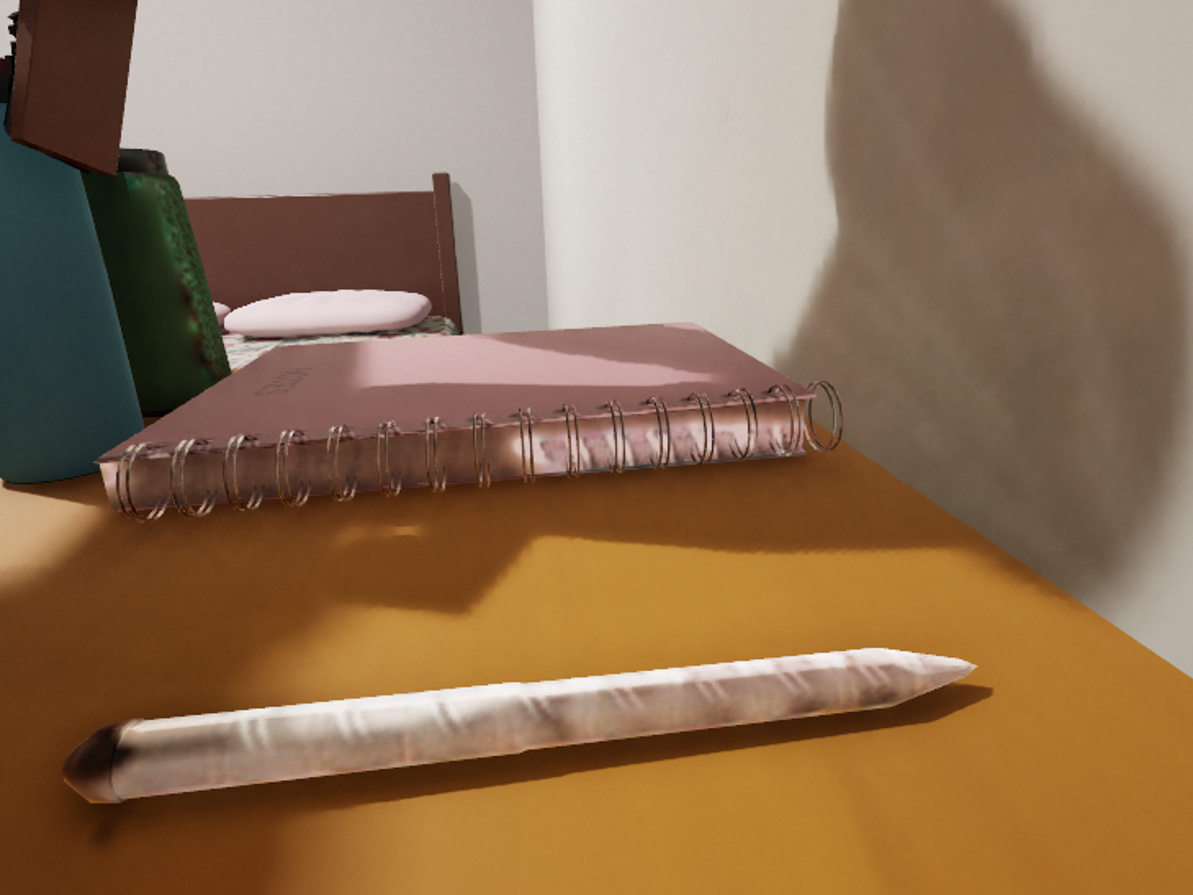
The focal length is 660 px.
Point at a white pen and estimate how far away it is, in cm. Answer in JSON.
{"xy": [871, 671], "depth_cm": 10.1}
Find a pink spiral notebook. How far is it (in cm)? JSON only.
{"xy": [364, 436], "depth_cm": 18.2}
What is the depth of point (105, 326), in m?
0.21
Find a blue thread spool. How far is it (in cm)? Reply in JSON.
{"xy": [5, 336], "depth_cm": 19.1}
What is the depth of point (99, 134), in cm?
19.3
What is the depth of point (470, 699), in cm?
9.5
